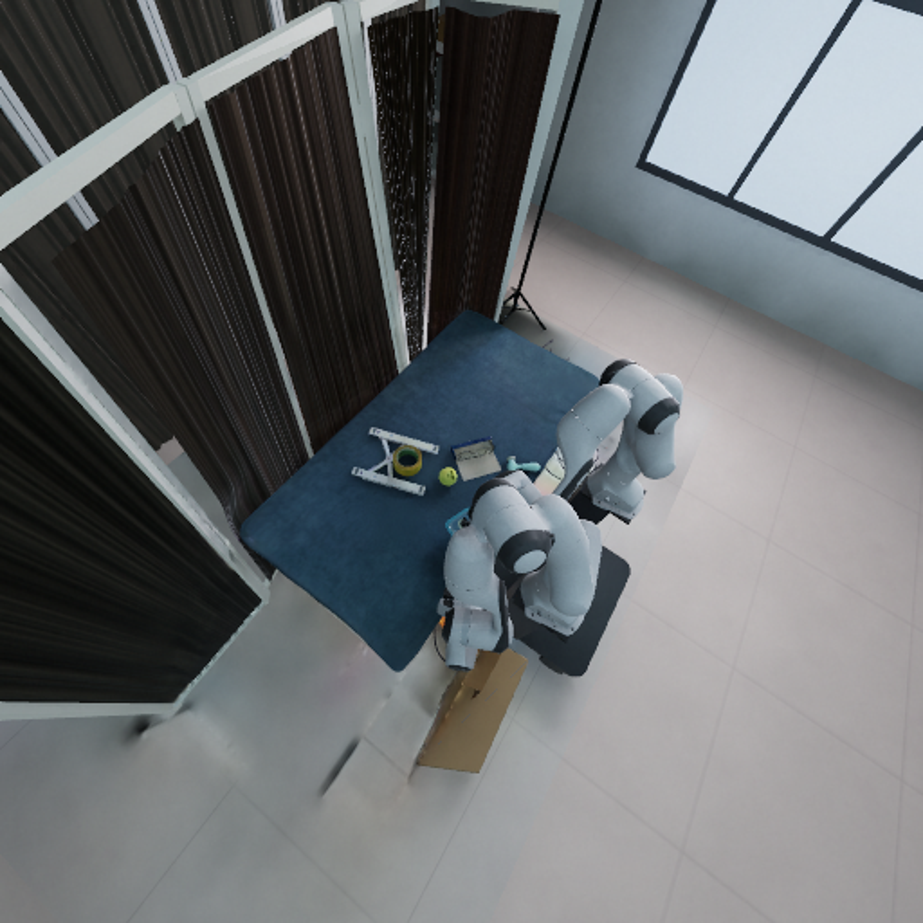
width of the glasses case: 16 cm
